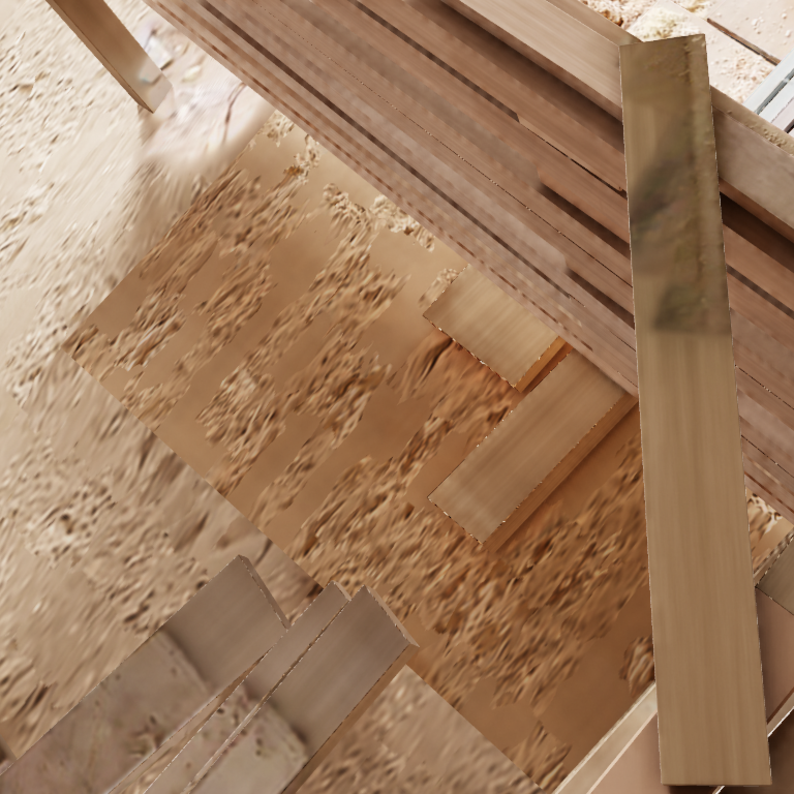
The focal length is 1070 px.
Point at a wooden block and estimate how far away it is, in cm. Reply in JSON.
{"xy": [492, 496], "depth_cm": 118.3}
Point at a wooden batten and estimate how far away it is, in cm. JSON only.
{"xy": [698, 410], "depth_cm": 53.6}
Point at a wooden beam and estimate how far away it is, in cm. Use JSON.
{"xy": [116, 50], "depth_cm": 202.7}
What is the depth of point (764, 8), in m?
1.353
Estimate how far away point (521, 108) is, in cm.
69.8
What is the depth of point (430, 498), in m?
1.200
